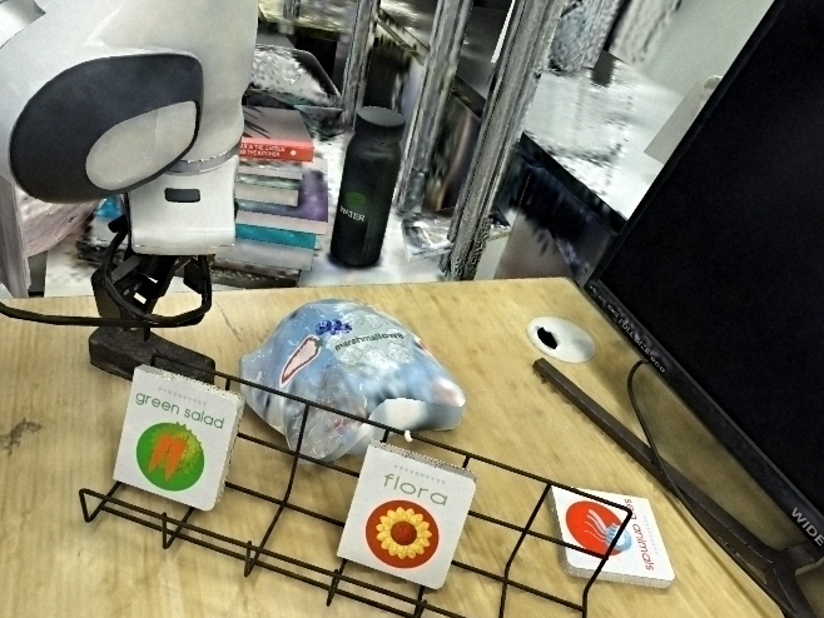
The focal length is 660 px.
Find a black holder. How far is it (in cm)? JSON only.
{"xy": [178, 534], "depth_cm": 52.2}
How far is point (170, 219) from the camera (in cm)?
41.1
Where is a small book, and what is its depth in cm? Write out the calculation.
Pixel: (410, 496)
Edge pixels: (387, 572), (425, 456)
Apparent size = √((425 - 387)² + (572 - 456)²) = 122 px
Physical size ≈ 10.2 cm
Depth = focal length · physical size / apparent size = 660 · 10.2 / 122 = 55.2 cm
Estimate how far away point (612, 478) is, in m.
0.680
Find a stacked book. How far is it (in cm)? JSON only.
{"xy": [256, 164], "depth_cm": 90.6}
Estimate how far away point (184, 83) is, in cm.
34.1
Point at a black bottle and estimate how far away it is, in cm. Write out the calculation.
Pixel: (353, 244)
Edge pixels: (351, 266), (383, 107)
Apparent size = √((383 - 351)² + (266 - 107)²) = 162 px
Physical size ≈ 23.4 cm
Depth = focal length · physical size / apparent size = 660 · 23.4 / 162 = 95.3 cm
